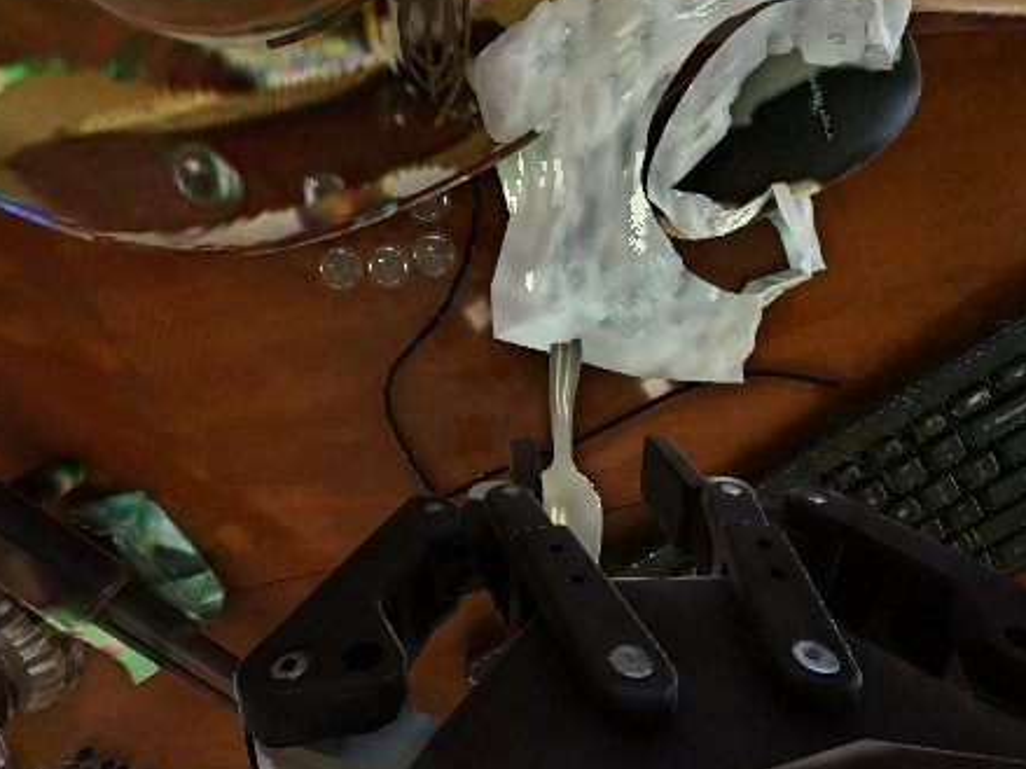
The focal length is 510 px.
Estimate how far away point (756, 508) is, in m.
0.12
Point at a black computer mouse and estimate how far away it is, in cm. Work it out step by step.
Position in the image: (795, 113)
Edges: (782, 54), (808, 196)
Span in the image = sqrt((808 - 782)**2 + (196 - 54)**2) = 144 px
Real span ~ 4.8 cm
Distance = focal length * real span / span in the image = 510 * 4.8 / 144 = 17.0 cm
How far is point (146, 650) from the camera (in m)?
0.20
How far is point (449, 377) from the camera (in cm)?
22.8
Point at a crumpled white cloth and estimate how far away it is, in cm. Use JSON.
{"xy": [573, 192], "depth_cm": 18.4}
